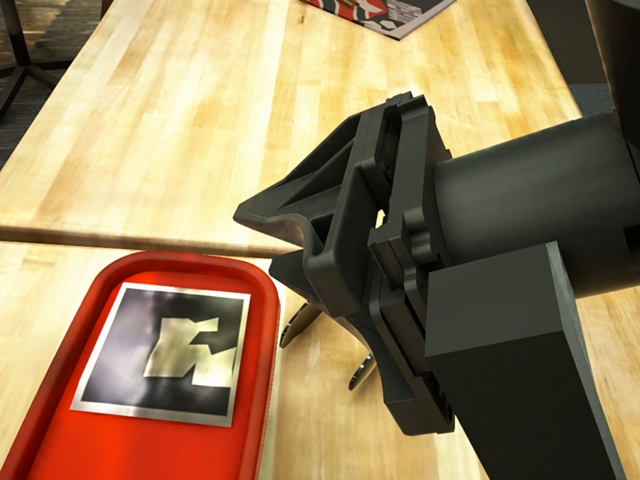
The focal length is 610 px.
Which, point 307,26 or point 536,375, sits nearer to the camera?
point 536,375

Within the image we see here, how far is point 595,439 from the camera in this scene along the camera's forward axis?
11.9 centimetres

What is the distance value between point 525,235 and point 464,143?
48.9 centimetres

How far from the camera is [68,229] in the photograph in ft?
1.672

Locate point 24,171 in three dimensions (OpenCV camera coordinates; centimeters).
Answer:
(-27.1, -6.3, 55.6)

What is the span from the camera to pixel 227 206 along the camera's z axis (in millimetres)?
545

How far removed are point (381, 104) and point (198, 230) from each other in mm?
313

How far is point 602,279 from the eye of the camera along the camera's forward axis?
18.1 cm

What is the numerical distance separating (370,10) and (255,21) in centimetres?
16.9

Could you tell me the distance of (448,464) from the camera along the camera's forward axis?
38.7cm

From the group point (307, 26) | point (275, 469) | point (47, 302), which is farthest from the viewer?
point (307, 26)

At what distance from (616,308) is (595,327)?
0.107 feet

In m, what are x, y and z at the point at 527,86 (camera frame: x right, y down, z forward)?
(0.256, -0.189, 0.748)

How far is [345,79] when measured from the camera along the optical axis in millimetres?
724

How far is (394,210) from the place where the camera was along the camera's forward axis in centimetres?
17.7

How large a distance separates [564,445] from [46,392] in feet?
0.873

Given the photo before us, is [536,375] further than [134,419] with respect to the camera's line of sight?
No

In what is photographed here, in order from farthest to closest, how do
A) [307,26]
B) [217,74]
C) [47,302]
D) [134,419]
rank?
[307,26]
[217,74]
[47,302]
[134,419]

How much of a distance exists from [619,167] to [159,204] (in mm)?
434

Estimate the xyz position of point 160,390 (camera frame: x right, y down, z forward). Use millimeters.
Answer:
(-84, 80, 320)

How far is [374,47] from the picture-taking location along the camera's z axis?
0.789 meters

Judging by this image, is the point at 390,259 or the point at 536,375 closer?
the point at 536,375

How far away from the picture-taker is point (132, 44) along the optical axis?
740 mm
